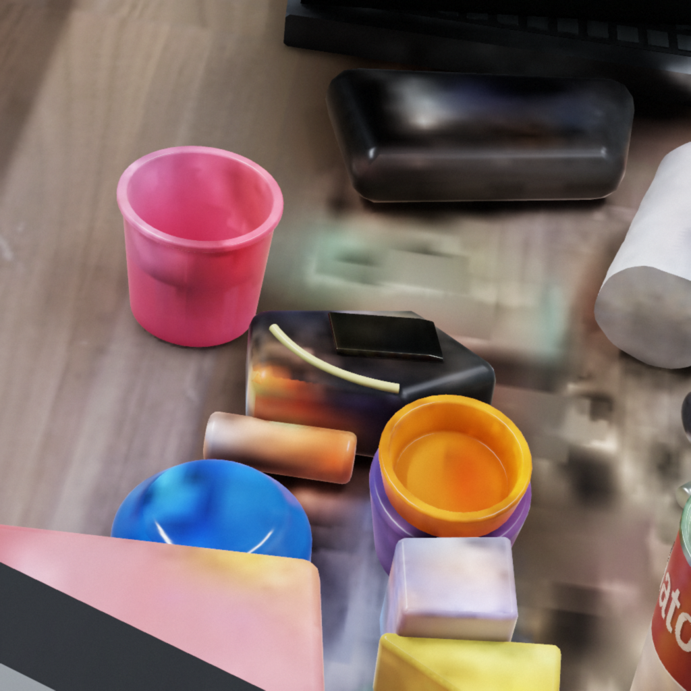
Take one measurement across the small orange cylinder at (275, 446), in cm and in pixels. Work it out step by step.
Actual size ≈ 5.6 cm
Opposite edges: (205, 436), (354, 459)
Apparent size = √((354 - 205)² + (459 - 436)²) = 151 px
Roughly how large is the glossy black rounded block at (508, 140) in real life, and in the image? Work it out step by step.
Actual size ≈ 12.9 cm
Opposite edges: (334, 133), (628, 146)
Apparent size = √((628 - 334)² + (146 - 133)²) = 294 px
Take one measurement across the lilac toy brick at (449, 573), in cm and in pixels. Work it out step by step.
Actual size ≈ 3.5 cm
Opposite edges: (449, 537), (449, 639)
Apparent size = 639 - 537 = 102 px
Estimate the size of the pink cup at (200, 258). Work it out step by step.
Actual size ≈ 8.2 cm
Opposite edges: (200, 146), (200, 346)
Apparent size = 346 - 146 = 200 px
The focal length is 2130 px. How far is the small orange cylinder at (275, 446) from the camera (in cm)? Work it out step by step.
Depth = focal length · actual size / apparent size = 2130 · 5.6 / 151 = 79.0 cm
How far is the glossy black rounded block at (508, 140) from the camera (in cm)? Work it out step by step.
Depth = focal length · actual size / apparent size = 2130 · 12.9 / 294 = 93.5 cm
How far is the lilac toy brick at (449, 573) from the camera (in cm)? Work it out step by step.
Depth = focal length · actual size / apparent size = 2130 · 3.5 / 102 = 73.1 cm
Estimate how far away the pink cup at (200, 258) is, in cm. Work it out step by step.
Depth = focal length · actual size / apparent size = 2130 · 8.2 / 200 = 87.3 cm
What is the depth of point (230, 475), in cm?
75.1
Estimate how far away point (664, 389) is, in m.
0.86
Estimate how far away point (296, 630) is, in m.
0.67
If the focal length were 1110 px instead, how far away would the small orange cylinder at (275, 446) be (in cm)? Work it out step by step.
Depth = focal length · actual size / apparent size = 1110 · 5.6 / 151 = 41.2 cm
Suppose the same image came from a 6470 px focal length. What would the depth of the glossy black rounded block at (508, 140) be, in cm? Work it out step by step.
Depth = focal length · actual size / apparent size = 6470 · 12.9 / 294 = 283.9 cm
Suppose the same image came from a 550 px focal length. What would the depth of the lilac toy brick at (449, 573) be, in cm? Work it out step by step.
Depth = focal length · actual size / apparent size = 550 · 3.5 / 102 = 18.9 cm
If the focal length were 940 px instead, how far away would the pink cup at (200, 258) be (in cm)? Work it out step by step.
Depth = focal length · actual size / apparent size = 940 · 8.2 / 200 = 38.5 cm
